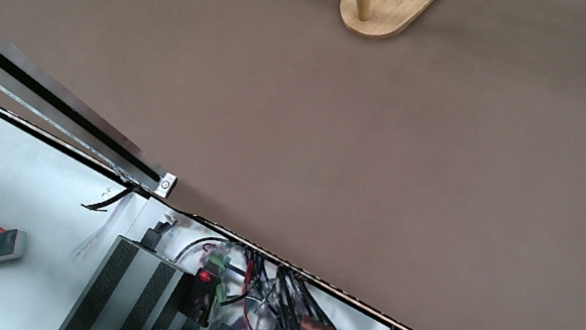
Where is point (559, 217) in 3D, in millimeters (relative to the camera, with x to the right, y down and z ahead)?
(382, 75, 661)

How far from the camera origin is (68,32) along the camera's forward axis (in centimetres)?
95.3

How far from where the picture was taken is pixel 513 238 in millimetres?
662

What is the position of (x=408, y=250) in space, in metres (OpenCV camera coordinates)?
(0.171, 0.126, 0.682)

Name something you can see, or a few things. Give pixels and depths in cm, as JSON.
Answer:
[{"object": "small box", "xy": [1, 246], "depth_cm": 78.9}]

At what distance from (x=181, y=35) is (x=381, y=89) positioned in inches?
15.72

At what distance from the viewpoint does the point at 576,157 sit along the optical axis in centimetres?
68.7

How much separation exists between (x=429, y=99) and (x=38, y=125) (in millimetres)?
703

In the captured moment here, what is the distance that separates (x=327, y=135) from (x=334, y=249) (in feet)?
0.621

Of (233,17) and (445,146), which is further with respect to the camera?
(233,17)

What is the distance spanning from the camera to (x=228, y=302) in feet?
2.175

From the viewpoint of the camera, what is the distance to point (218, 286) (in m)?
0.710

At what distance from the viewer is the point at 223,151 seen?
795 millimetres

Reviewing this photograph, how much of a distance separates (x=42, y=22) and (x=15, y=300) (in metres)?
0.553

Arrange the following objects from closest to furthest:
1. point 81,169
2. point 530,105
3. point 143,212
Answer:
point 530,105 → point 143,212 → point 81,169

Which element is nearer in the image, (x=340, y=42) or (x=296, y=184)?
(x=296, y=184)

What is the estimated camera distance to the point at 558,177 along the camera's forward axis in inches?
26.84

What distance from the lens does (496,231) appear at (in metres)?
0.670
